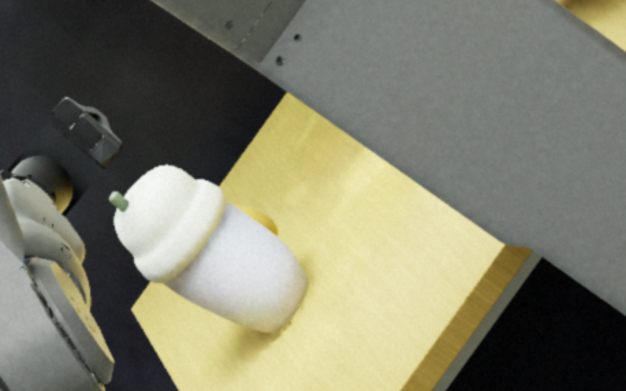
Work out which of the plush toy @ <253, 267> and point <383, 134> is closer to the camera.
point <383, 134>
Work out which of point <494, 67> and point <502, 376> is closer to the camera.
point <494, 67>
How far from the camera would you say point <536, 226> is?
Somewhere near 3.44 m.
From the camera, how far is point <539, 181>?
Around 3.44 m.
